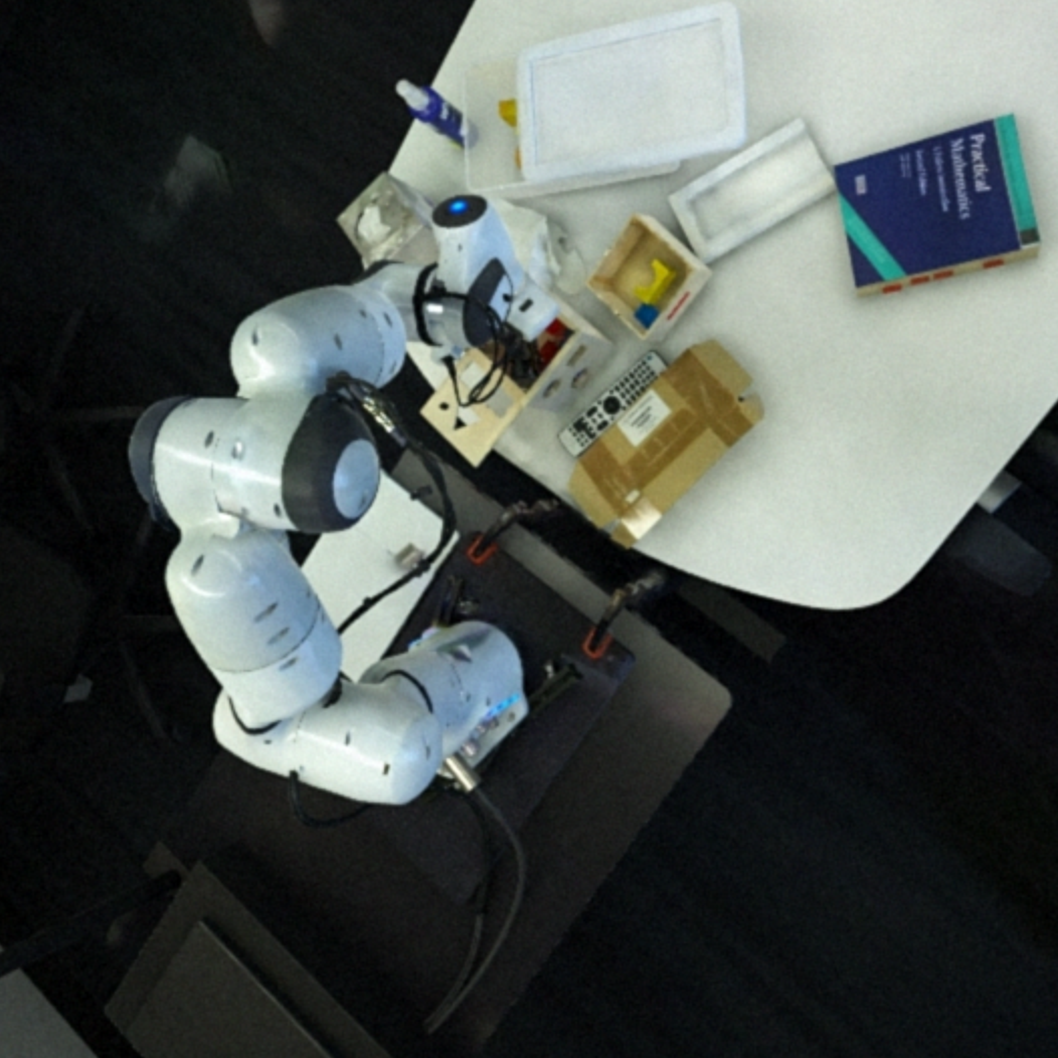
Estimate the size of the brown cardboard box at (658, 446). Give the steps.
Physical size ≈ 31.5 cm
Opposite edges: (587, 515), (741, 368)
Apparent size = √((741 - 587)² + (515 - 368)²) = 213 px
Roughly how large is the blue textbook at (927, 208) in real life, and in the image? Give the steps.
Physical size ≈ 23.8 cm
Opposite edges: (845, 228), (1027, 184)
Apparent size = √((1027 - 845)² + (228 - 184)²) = 187 px
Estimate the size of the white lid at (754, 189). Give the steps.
Physical size ≈ 22.0 cm
Opposite edges: (684, 230), (818, 153)
Apparent size = √((818 - 684)² + (230 - 153)²) = 155 px
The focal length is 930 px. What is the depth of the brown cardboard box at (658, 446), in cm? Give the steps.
Distance from the camera = focal length · physical size / apparent size = 930 · 31.5 / 213 = 137.5 cm
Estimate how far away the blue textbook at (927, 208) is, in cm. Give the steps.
Distance from the camera = focal length · physical size / apparent size = 930 · 23.8 / 187 = 118.4 cm
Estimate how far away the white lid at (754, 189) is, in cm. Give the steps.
Distance from the camera = focal length · physical size / apparent size = 930 · 22.0 / 155 = 132.0 cm
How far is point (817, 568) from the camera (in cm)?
133.9
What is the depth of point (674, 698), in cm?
125.4
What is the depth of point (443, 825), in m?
1.344
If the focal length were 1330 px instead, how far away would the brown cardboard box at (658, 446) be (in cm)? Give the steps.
Distance from the camera = focal length · physical size / apparent size = 1330 · 31.5 / 213 = 196.7 cm
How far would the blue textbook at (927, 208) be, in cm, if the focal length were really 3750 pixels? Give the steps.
Distance from the camera = focal length · physical size / apparent size = 3750 · 23.8 / 187 = 477.3 cm
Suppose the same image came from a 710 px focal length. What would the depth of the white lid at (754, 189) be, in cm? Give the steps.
Distance from the camera = focal length · physical size / apparent size = 710 · 22.0 / 155 = 100.8 cm
